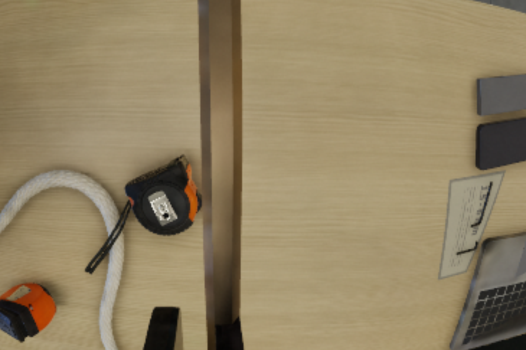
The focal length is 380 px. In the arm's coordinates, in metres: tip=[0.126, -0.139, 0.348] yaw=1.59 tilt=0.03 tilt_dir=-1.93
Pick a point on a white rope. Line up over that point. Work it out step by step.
White rope: pixel (94, 187)
Going straight down, the gripper lands at: (220, 124)
Error right in the image ≈ -0.137 m
Error up in the image ≈ -0.067 m
Image right, in the arm's axes = (cos(yaw), sin(yaw)) = (cos(1.59), sin(1.59)) = (-0.019, 1.000)
Image up, in the arm's axes = (-sin(yaw), cos(yaw)) = (-1.000, -0.019)
Move = error right × image right + error up × image up = -0.137 × (-0.019, 1.000) + (-0.067) × (-1.000, -0.019) = (0.070, -0.136) m
Target = tip + move = (0.126, -0.139) + (0.070, -0.136) = (0.196, -0.275) m
Length of the move = √(0.070² + (-0.136)²) = 0.153 m
Already lined up (within 0.02 m)? 0.153 ≥ 0.02, so no
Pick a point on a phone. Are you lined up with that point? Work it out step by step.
Phone: pixel (496, 150)
Going straight down, the gripper lands at: (220, 124)
Error right in the image ≈ 0.336 m
Error up in the image ≈ -0.023 m
Image right, in the arm's axes = (cos(yaw), sin(yaw)) = (cos(1.59), sin(1.59)) = (-0.019, 1.000)
Image up, in the arm's axes = (-sin(yaw), cos(yaw)) = (-1.000, -0.019)
Move = error right × image right + error up × image up = 0.336 × (-0.019, 1.000) + (-0.023) × (-1.000, -0.019) = (0.017, 0.336) m
Target = tip + move = (0.126, -0.139) + (0.017, 0.336) = (0.143, 0.197) m
Length of the move = √(0.017² + 0.336²) = 0.336 m
Lined up (within 0.02 m)? 0.336 ≥ 0.02, so no
